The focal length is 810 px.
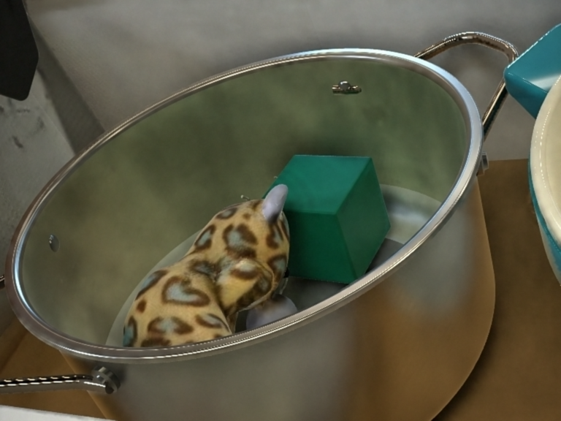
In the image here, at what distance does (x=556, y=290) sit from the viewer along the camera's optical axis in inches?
9.04

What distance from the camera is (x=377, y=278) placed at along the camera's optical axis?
0.537ft

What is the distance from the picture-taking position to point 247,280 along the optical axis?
22.5cm

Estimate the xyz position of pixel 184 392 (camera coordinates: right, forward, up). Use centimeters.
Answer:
(-2.1, 17.7, -4.0)

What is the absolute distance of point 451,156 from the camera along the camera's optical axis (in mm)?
236

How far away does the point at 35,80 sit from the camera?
302mm

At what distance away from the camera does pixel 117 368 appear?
7.04 inches

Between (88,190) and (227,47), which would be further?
(227,47)

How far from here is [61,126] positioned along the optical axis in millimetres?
315

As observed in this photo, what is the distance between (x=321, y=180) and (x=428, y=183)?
0.035m

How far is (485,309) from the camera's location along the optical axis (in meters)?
0.208

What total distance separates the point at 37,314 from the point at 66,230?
57mm

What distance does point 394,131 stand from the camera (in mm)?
258

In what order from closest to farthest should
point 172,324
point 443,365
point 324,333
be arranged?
1. point 324,333
2. point 443,365
3. point 172,324

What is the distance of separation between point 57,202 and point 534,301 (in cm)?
14.1

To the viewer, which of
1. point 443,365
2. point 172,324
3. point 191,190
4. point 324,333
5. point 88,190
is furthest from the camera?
point 191,190

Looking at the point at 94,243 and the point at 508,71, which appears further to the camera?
the point at 94,243

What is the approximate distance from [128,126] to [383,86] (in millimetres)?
82

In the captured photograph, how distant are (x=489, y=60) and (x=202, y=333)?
123mm

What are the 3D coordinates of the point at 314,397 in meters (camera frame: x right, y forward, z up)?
(0.007, 0.178, -0.041)

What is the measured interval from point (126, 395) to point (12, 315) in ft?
0.399

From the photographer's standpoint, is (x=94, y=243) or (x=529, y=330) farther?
(x=94, y=243)

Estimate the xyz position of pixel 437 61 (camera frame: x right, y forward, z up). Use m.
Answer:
(0.050, 0.260, 0.048)
